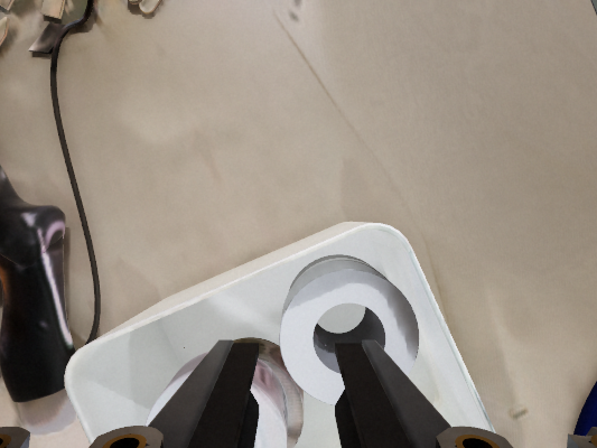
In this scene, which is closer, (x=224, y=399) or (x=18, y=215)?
(x=224, y=399)

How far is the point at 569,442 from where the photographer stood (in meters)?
0.06

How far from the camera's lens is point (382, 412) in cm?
7.9

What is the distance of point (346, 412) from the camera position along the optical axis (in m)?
0.11

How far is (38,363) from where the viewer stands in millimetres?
191

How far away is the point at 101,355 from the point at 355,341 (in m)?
0.11

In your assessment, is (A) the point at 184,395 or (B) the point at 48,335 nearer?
(A) the point at 184,395

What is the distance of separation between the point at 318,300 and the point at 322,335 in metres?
0.05

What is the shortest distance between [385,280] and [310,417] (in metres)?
0.10

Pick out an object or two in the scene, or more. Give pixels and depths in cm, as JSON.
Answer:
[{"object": "black handle", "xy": [39, 314], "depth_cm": 19.3}, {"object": "white roll", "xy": [379, 294], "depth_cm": 15.7}]

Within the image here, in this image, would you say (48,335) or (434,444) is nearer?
(434,444)

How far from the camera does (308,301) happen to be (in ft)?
0.52

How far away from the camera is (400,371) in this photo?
0.318ft

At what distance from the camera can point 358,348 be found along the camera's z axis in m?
0.12

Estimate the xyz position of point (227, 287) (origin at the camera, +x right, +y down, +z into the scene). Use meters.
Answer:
(-0.024, 0.021, 0.138)

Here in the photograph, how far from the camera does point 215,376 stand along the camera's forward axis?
9.4cm

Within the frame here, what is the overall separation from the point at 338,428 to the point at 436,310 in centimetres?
5.3

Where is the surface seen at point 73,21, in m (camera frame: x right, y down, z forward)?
(-0.114, -0.103, 0.207)
